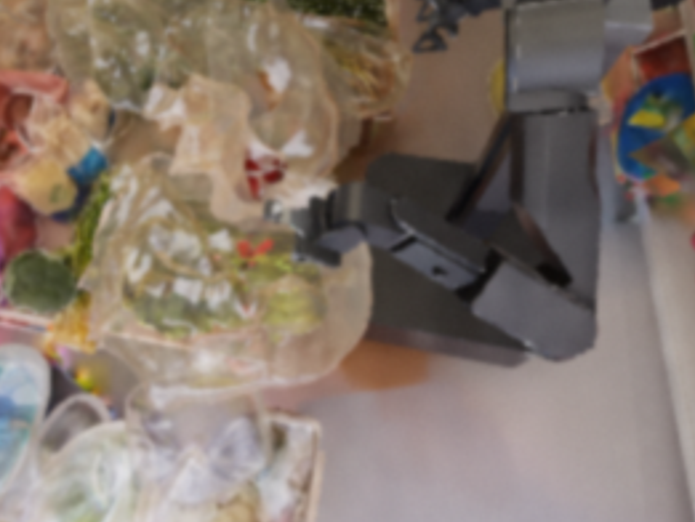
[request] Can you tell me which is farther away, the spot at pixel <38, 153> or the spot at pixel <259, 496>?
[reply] spot at pixel <259, 496>
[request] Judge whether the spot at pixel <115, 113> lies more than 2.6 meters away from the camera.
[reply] nope
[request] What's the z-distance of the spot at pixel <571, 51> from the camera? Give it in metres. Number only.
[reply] 0.652
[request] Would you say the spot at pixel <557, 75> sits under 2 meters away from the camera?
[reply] yep
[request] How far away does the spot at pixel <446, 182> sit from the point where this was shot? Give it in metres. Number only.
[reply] 1.803
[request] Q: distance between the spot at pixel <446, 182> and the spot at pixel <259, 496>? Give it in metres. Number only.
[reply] 1.108
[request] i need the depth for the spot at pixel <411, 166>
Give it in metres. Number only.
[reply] 1.816
